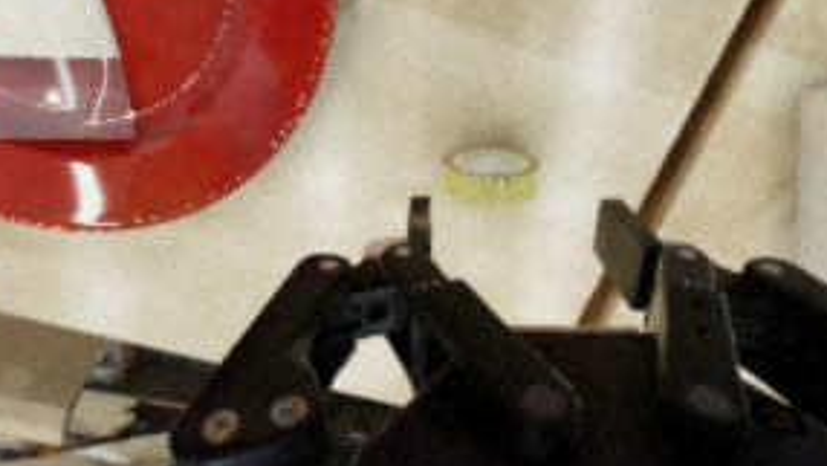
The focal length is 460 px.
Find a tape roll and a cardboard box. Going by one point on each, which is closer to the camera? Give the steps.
Tape roll: at (487, 178), depth ≈ 19.5 cm
Cardboard box: at (111, 415), depth ≈ 133.8 cm
Compare the depths: 19.5 < 133.8
Closer to the camera: tape roll
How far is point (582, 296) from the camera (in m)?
0.273
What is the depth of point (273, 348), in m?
0.087
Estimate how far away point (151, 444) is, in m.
1.399
